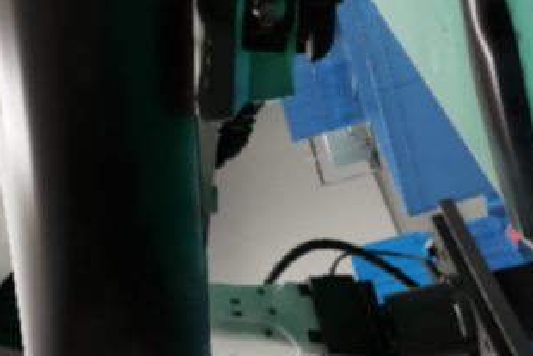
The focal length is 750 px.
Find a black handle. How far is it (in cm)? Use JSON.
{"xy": [509, 86], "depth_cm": 38.9}
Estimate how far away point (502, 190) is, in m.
0.424
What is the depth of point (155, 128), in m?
0.105
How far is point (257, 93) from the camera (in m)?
0.144
